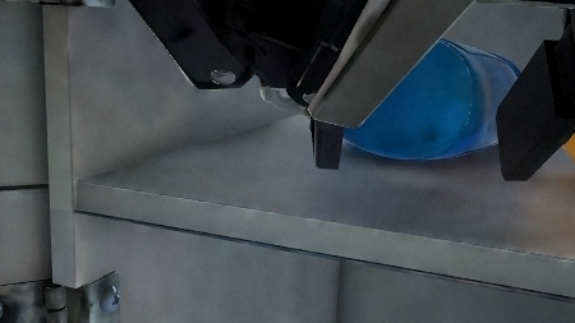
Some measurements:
Comparing the surface at (189, 292) and the surface at (215, 208), the smaller distance from the camera belongs to the surface at (215, 208).
The distance from the camera to the surface at (187, 254) is 241mm.
Measured from the camera, the surface at (348, 160) is 221mm away.
Out of the surface at (452, 174) and the surface at (225, 69), closest to the camera is the surface at (225, 69).
The z-distance from the camera to the surface at (97, 171) is 185mm.
